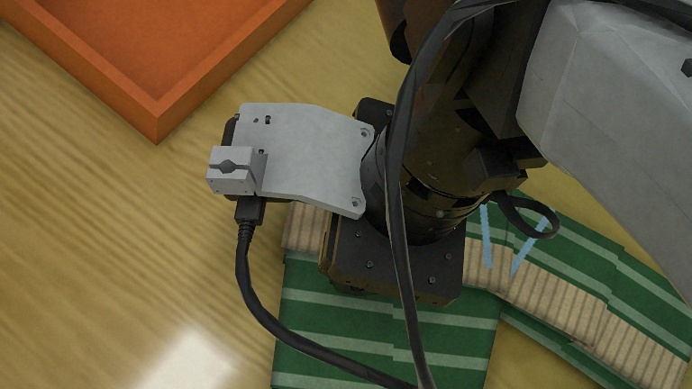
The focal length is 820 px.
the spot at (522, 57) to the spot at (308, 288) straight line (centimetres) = 28.9
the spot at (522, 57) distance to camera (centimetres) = 24.2
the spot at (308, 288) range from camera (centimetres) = 50.3
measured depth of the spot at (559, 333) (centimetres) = 52.5
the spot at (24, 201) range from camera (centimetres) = 49.4
